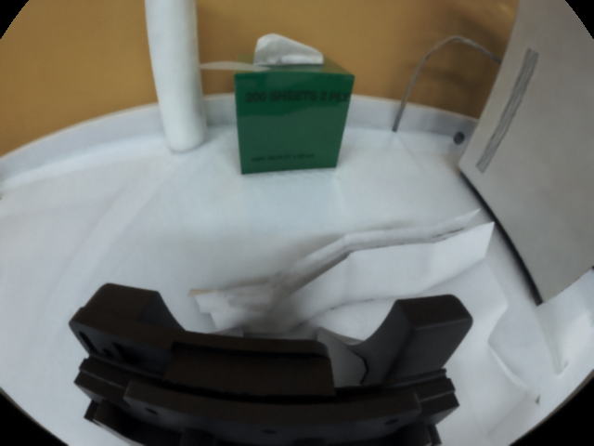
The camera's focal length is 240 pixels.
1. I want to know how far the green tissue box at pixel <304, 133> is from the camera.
0.241m
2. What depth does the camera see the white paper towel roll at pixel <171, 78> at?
0.215m
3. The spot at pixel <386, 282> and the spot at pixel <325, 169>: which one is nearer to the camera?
The spot at pixel <386, 282>
